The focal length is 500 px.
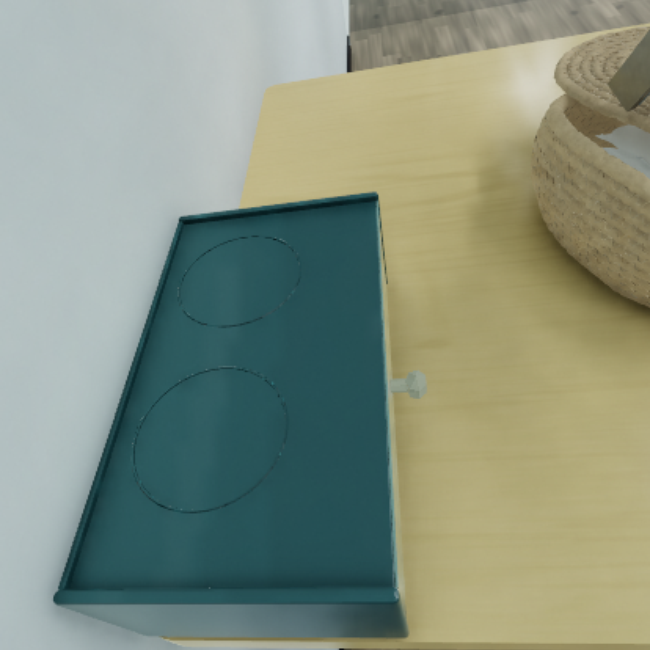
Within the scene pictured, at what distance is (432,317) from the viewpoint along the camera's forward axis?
36.3cm

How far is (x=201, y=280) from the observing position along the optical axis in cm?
30.9

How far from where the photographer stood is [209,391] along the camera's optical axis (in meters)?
0.25

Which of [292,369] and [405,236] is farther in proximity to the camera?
[405,236]

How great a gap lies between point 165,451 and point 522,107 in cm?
48.7

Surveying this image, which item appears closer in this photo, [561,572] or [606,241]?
[561,572]

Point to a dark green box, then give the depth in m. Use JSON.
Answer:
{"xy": [284, 341], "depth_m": 0.266}

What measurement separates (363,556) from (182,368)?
5.37 inches

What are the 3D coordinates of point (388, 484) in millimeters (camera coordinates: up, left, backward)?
(-67, -26, -205)

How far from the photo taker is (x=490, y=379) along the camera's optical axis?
0.32 metres

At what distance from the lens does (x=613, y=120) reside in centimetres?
41.0

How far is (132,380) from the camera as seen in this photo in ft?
0.87

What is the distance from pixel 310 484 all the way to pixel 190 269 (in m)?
0.17

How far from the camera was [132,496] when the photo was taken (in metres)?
0.22

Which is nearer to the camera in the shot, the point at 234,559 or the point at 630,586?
the point at 234,559

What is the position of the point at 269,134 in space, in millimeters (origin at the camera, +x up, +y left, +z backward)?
(214, 64, -574)

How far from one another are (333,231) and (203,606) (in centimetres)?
21.8

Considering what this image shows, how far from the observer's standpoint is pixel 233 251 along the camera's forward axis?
0.32 meters
